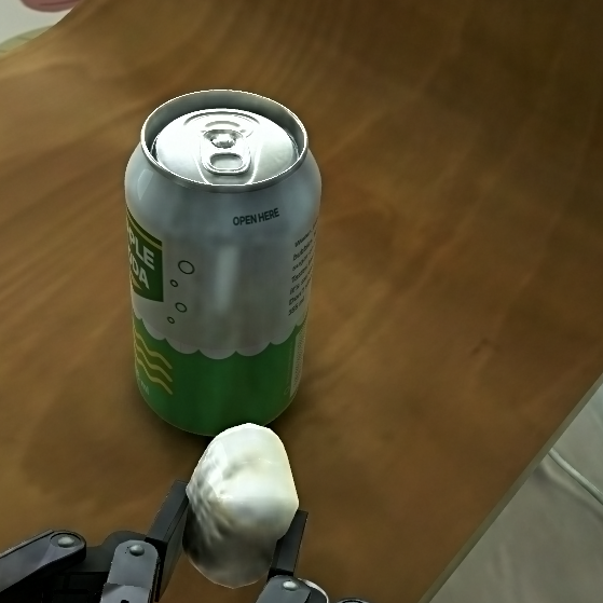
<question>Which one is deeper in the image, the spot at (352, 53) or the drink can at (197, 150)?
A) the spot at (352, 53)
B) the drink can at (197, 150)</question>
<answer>A)</answer>
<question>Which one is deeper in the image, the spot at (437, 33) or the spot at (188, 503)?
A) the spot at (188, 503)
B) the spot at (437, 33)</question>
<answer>B)</answer>
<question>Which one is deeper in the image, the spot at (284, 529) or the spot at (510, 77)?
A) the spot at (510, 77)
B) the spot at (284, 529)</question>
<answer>A)</answer>
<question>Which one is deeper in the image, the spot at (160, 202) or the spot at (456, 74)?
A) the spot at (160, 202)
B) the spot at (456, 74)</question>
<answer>B)</answer>
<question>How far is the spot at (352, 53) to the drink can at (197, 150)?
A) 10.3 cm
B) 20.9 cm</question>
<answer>B)</answer>
